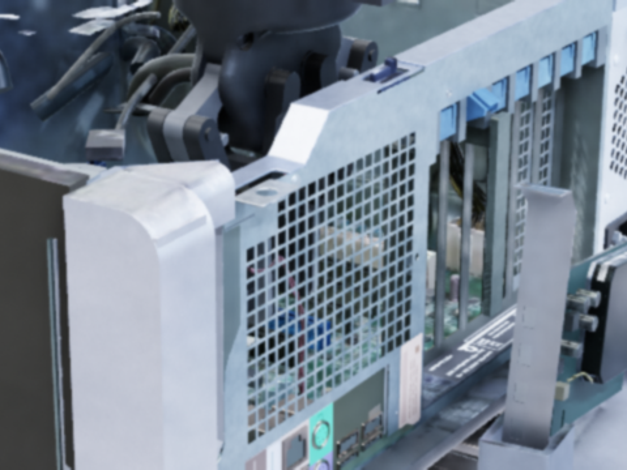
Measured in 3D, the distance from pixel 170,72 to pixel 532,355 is 0.32 m.
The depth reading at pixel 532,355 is 0.76 m.
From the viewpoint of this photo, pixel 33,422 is 0.68 m away.
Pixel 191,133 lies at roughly 0.77 m from the camera.
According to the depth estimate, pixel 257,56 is 0.79 m from the camera.
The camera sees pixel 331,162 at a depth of 0.73 m.
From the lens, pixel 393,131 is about 0.76 m away.
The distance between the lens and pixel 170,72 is 1.02 m.
